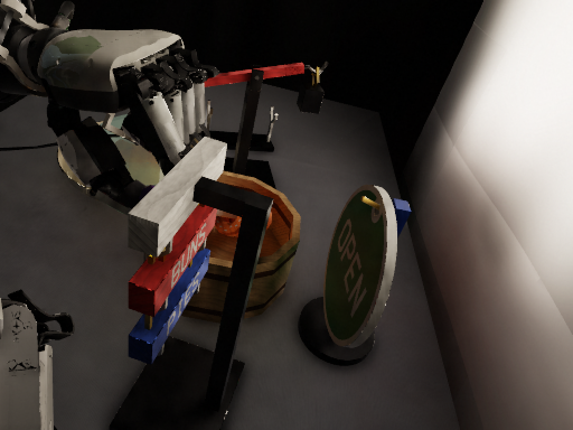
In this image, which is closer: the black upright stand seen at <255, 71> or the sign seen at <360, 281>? The sign.
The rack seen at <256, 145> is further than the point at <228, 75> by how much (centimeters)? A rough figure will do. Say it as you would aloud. Eighteen centimetres.
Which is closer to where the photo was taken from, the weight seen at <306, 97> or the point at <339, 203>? The weight seen at <306, 97>.
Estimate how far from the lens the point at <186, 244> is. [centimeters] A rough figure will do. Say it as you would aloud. Twenty-three centimetres.
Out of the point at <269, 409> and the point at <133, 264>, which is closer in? The point at <269, 409>.
